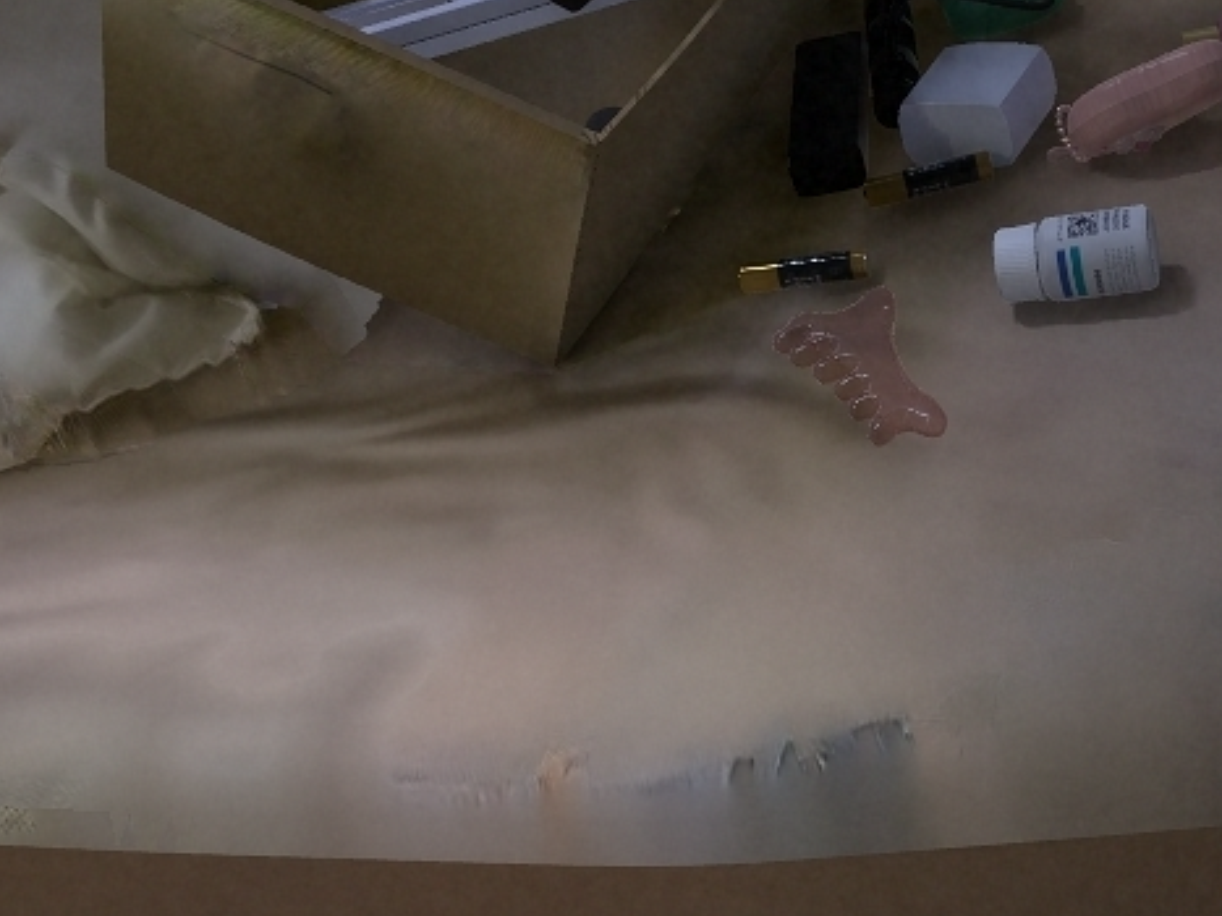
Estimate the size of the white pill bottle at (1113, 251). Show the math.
Actual size ≈ 4.0 cm
Edges: (1036, 262), (1158, 245)
Size in the image = √((1158 - 1036)² + (262 - 245)²) = 123 px
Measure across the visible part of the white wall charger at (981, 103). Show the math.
Actual size ≈ 5.4 cm
Edges: (903, 101), (1051, 106)
Size in the image = √((1051 - 903)² + (106 - 101)²) = 148 px
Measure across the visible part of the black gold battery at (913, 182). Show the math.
Actual size ≈ 4.5 cm
Edges: (863, 195), (991, 163)
Size in the image = √((991 - 863)² + (195 - 163)²) = 132 px
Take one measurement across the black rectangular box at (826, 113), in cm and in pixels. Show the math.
Actual size ≈ 2.8 cm
Edges: (790, 112), (868, 115)
Size in the image = √((868 - 790)² + (115 - 112)²) = 78 px
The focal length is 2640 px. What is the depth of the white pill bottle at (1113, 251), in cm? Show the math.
Distance from the camera = focal length · actual size / size in the image = 2640 · 4.0 / 123 = 85.9 cm
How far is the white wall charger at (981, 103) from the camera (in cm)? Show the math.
Distance from the camera = focal length · actual size / size in the image = 2640 · 5.4 / 148 = 96.3 cm
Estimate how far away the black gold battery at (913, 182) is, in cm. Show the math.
Distance from the camera = focal length · actual size / size in the image = 2640 · 4.5 / 132 = 90.0 cm
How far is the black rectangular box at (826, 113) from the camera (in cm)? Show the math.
Distance from the camera = focal length · actual size / size in the image = 2640 · 2.8 / 78 = 94.8 cm
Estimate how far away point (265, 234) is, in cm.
93.5
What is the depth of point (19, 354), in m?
0.94
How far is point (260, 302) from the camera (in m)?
0.96
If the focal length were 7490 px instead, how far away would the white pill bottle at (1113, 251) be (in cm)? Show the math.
Distance from the camera = focal length · actual size / size in the image = 7490 · 4.0 / 123 = 243.6 cm
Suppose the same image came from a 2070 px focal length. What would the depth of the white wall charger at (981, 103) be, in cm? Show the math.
Distance from the camera = focal length · actual size / size in the image = 2070 · 5.4 / 148 = 75.5 cm
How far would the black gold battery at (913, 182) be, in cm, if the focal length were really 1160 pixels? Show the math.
Distance from the camera = focal length · actual size / size in the image = 1160 · 4.5 / 132 = 39.5 cm
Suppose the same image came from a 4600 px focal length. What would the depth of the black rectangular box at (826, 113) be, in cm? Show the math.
Distance from the camera = focal length · actual size / size in the image = 4600 · 2.8 / 78 = 165.1 cm
